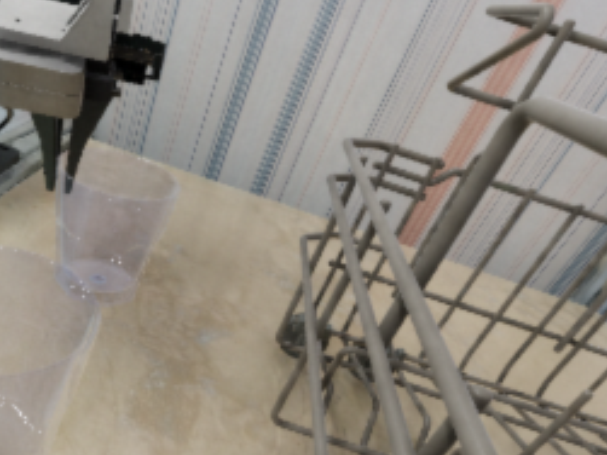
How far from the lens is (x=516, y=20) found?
0.29m

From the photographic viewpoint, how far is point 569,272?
0.82 meters

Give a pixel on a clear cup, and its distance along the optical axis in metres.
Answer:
(6, 342), 0.206 metres

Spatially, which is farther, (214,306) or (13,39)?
(214,306)

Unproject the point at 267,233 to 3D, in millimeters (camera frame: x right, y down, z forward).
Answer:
(-51, 9, 558)

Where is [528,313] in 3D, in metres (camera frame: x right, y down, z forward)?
(0.240, 0.106, 0.646)

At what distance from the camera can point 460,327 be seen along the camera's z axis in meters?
0.54

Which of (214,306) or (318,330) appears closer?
(318,330)

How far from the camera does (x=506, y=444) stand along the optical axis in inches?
15.19

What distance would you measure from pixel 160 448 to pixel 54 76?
19.0 centimetres

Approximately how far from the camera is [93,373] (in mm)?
265

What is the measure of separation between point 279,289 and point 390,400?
33.0cm

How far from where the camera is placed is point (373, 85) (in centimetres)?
69.7

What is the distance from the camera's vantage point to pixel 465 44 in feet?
2.26

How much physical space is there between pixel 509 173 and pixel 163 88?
0.47 m

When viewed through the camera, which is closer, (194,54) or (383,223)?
(383,223)

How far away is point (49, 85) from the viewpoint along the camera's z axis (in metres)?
0.20

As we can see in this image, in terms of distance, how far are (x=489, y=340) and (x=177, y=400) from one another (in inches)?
14.07
